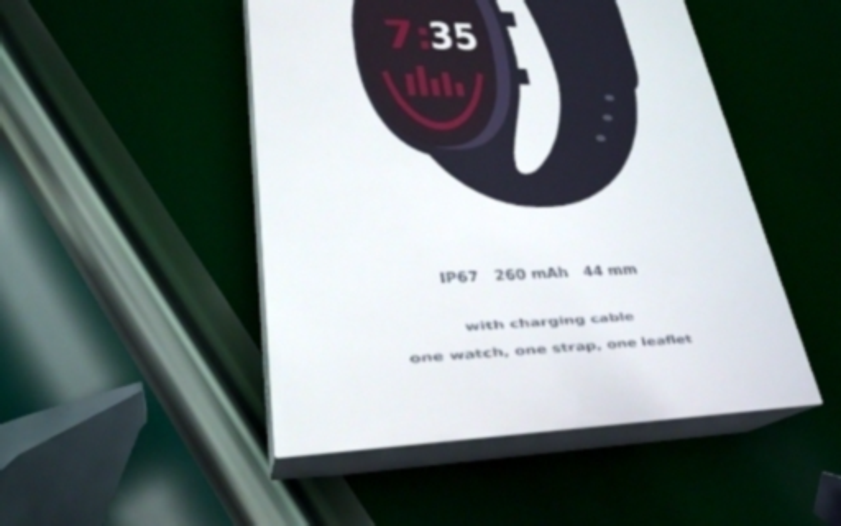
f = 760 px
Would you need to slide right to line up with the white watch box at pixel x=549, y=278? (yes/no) Yes
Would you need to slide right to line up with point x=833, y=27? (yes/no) Yes
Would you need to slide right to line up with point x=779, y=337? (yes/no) Yes
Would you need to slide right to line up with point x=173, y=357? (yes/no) No
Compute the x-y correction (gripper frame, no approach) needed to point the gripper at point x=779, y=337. The in-plane displacement from the gripper axis to point x=779, y=337 amounts to 0.059 meters to the right and 0.016 meters down.
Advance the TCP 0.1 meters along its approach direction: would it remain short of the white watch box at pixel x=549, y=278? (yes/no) No
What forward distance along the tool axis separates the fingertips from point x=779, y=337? 0.057 meters from the fingertips.
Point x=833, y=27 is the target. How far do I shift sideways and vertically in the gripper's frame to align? The sideways and vertical offset from the gripper's axis to point x=833, y=27 is 0.110 meters to the right and 0.027 meters up.
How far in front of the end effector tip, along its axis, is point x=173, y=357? Estimated 0.052 meters.
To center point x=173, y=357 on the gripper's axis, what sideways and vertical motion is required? Move 0.053 meters to the left and 0.018 meters down.
